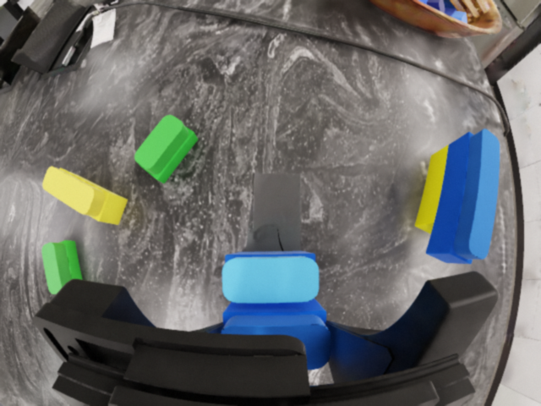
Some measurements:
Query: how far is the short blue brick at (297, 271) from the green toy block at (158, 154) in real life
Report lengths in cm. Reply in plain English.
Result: Close to 17.0cm.
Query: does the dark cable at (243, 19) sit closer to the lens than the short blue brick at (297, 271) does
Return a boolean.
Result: False
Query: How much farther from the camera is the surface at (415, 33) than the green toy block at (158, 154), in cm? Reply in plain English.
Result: That's about 8.1cm.
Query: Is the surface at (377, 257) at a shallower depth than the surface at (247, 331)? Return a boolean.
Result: False
